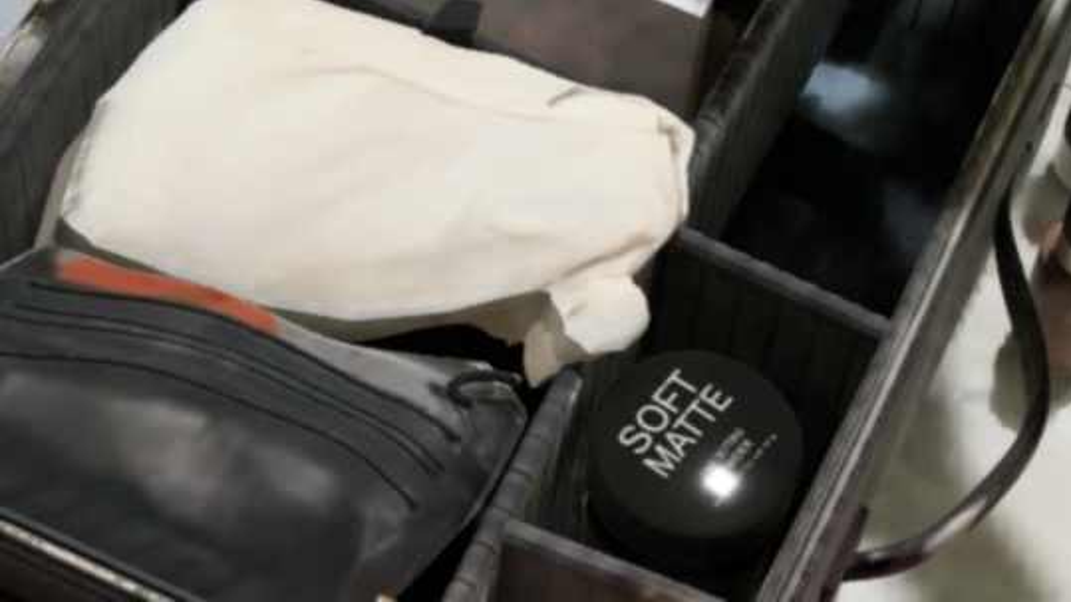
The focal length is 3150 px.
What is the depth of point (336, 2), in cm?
121.2
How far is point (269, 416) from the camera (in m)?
1.068
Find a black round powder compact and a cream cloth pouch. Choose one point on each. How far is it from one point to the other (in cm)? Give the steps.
Black round powder compact: at (666, 450), depth: about 111.2 cm
Cream cloth pouch: at (326, 130), depth: about 114.6 cm
Offset across the image: about 16.7 cm
Depth offset = 114.6 - 111.2 = 3.4 cm
Distance = sqrt(offset across the image^2 + depth offset^2) = sqrt(16.7^2 + 3.4^2) = 17.0 cm
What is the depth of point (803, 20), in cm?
129.0
